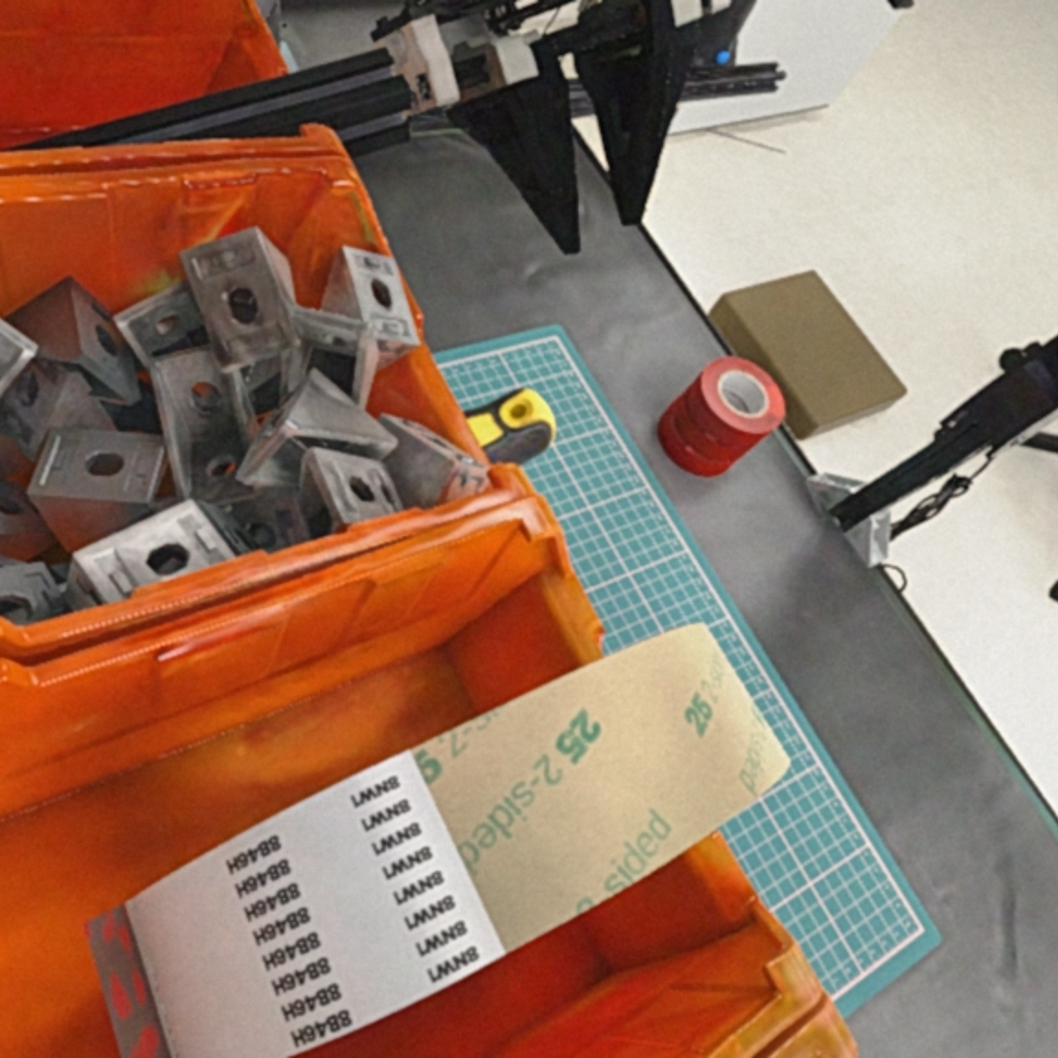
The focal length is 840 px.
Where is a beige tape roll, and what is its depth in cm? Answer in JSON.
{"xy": [371, 935], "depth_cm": 9.8}
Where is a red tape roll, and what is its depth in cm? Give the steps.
Pixel: (719, 373)
Opposite edges: (703, 370), (767, 434)
Size in the image = √((767 - 703)² + (434 - 370)²) = 91 px
True size ≈ 5.8 cm
Distance = focal length · true size / size in the image = 840 · 5.8 / 91 = 53.5 cm
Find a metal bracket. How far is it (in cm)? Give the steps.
Pixel: (217, 280)
Opposite edges: (225, 237), (268, 357)
Size in the image = √((268 - 225)² + (357 - 237)²) = 127 px
True size ≈ 2.9 cm
Distance = focal length · true size / size in the image = 840 · 2.9 / 127 = 19.2 cm
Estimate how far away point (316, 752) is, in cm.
21.3
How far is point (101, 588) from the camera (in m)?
0.16
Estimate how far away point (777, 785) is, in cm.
48.9
